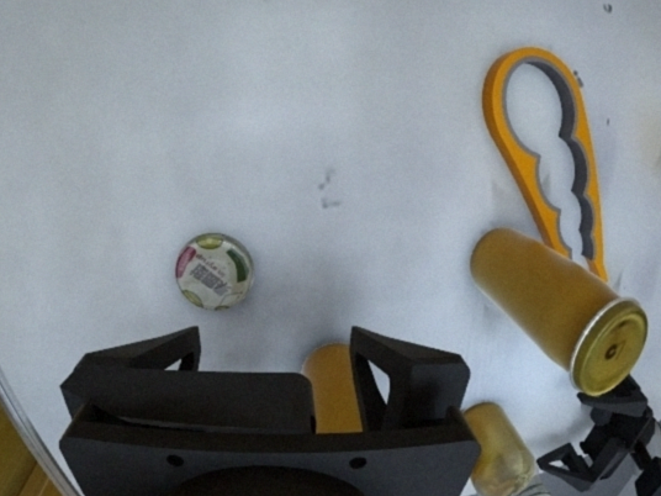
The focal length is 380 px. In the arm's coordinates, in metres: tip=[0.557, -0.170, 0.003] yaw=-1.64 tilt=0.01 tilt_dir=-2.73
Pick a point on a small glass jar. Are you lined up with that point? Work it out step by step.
Small glass jar: at (509, 475)
Spot straight below the gripper: (276, 265)
Gap right in the image ≈ 0.193 m
Gap up in the image ≈ -0.146 m
Image right, in the arm's axes = (cos(yaw), sin(yaw)) = (cos(-1.64), sin(-1.64)) = (-0.069, -0.998)
Image up, in the arm's axes = (-sin(yaw), cos(yaw)) = (0.998, -0.069)
Move = gap right * image right + gap up * image up = 0.193 * (-0.069, -0.998) + (-0.146) * (0.998, -0.069) = (-0.159, -0.183) m
New position = tip + move = (0.557, -0.170) + (-0.159, -0.183) = (0.398, -0.353) m
Distance to move = sqrt((-0.159)^2 + (-0.183)^2) = 0.242 m
Lined up (within 0.02 m)? 0.242 >= 0.02, so no
